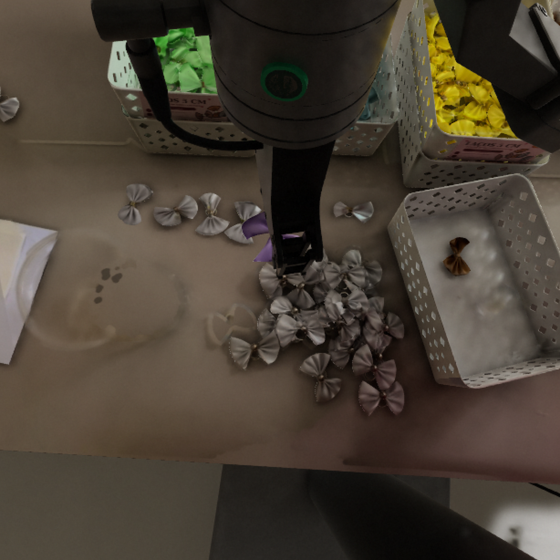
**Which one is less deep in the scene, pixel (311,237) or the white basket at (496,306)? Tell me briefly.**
Pixel (311,237) is nearer.

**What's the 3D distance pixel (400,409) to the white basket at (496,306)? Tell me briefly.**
roughly 14.9 cm

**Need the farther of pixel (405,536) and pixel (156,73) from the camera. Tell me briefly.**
pixel (405,536)

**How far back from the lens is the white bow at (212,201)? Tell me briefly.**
The white bow at (212,201) sits about 43.0 cm away.

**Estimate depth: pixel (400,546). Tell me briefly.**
It's roughly 37.5 cm from the lens.

